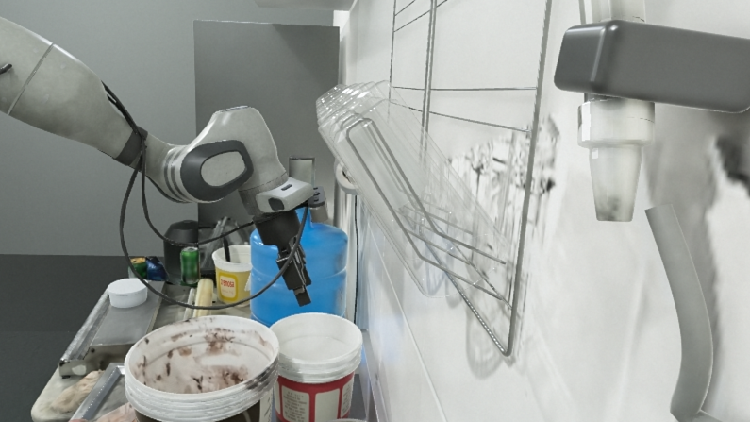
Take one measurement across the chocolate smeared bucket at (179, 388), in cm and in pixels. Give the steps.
Physical span ≈ 20.0 cm
Edge pixels: (135, 418), (270, 418)
Span in the image = 270 - 135 = 135 px
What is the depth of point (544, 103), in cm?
29.0
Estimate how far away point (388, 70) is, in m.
0.912
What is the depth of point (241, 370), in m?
0.889
